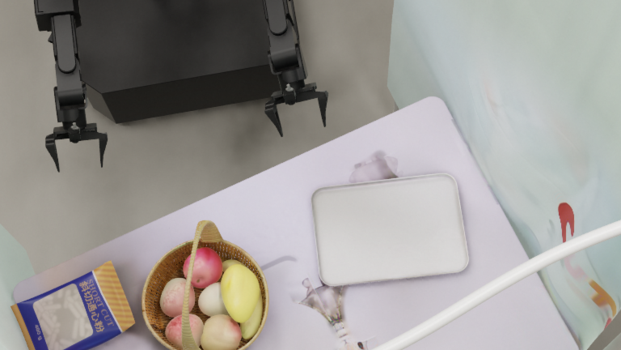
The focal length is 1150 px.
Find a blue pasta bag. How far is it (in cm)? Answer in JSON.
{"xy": [73, 327], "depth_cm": 234.5}
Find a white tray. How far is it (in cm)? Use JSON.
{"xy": [346, 251], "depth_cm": 236.9}
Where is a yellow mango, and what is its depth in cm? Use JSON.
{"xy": [238, 304], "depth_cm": 225.1}
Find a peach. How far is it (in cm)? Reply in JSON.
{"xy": [221, 329], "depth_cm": 227.2}
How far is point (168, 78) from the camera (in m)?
3.072
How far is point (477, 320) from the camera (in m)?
2.302
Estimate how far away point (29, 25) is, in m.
3.437
